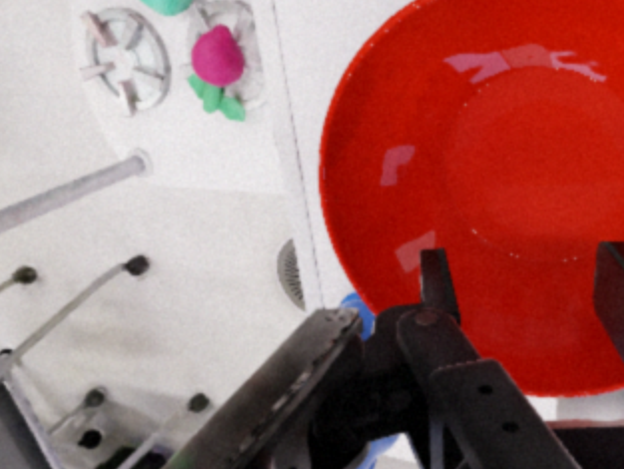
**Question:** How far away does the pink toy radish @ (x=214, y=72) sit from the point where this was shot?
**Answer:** Depth: 716mm.

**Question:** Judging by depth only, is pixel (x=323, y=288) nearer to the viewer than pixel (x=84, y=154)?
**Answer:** Yes

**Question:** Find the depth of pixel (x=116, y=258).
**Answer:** Close to 1783mm.

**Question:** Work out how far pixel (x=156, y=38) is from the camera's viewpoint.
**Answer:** It's roughly 809mm from the lens.

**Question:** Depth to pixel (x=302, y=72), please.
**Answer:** Pixel (x=302, y=72) sits about 290mm away.

